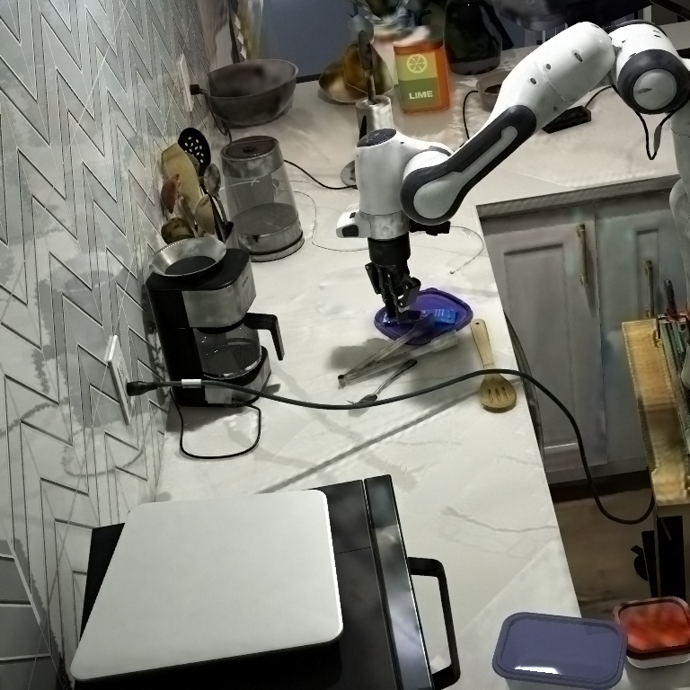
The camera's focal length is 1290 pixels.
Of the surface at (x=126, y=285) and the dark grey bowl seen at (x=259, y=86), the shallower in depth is the surface at (x=126, y=285).
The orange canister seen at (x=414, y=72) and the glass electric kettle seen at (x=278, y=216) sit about 77 centimetres from each other.
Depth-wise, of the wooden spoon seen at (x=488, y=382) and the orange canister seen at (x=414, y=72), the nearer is the wooden spoon.
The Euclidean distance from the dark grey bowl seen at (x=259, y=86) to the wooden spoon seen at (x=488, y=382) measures 162 centimetres.
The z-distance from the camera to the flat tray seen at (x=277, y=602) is 135 centimetres.
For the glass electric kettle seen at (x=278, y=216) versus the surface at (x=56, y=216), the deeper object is the glass electric kettle seen at (x=278, y=216).
